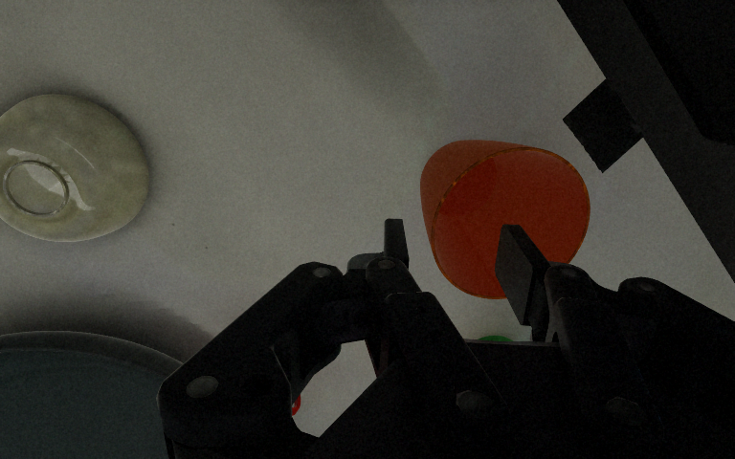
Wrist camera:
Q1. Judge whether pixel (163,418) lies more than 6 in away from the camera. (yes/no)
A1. No.

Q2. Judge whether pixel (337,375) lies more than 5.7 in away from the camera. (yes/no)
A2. Yes.

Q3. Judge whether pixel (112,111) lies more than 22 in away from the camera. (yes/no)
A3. No.

